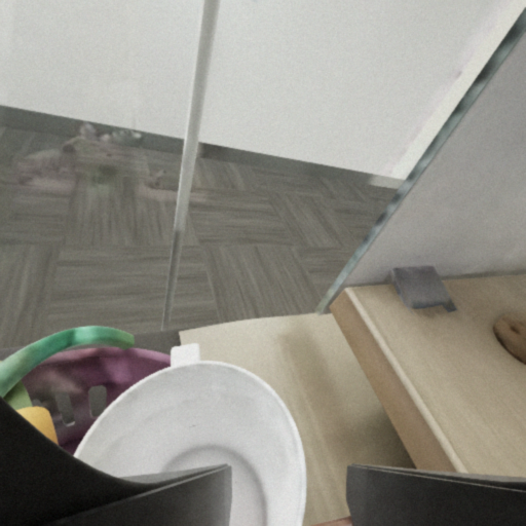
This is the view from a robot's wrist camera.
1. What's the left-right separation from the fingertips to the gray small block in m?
Estimate: 0.117 meters right.
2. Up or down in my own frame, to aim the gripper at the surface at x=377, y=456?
Move down.
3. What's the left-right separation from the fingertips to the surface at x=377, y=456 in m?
Estimate: 0.103 meters right.
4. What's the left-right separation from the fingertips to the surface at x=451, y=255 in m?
Estimate: 0.166 meters right.
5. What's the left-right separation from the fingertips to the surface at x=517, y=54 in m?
Estimate: 0.104 meters right.
